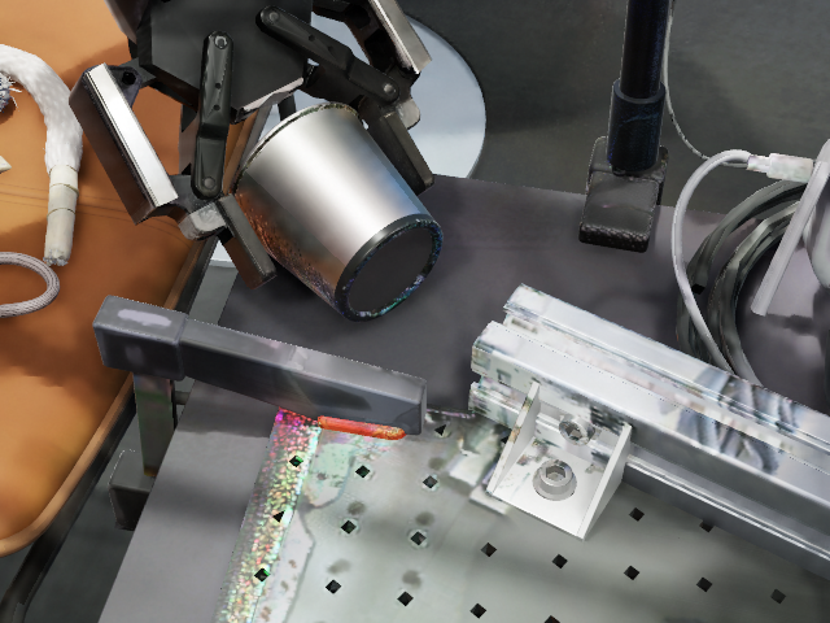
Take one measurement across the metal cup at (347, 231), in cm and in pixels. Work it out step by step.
Physical size ≈ 9.1 cm
Endpoints: (272, 127), (400, 304)
Size in pixels = √((400 - 272)² + (304 - 127)²) = 218 px
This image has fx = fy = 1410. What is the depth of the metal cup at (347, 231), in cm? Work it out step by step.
Distance from the camera = focal length · physical size / size in pixels = 1410 · 9.1 / 218 = 58.9 cm
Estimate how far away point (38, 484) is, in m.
0.582
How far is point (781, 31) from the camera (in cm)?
206.4
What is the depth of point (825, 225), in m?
0.520
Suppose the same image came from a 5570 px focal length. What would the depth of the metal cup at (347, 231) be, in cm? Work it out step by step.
Distance from the camera = focal length · physical size / size in pixels = 5570 · 9.1 / 218 = 232.5 cm
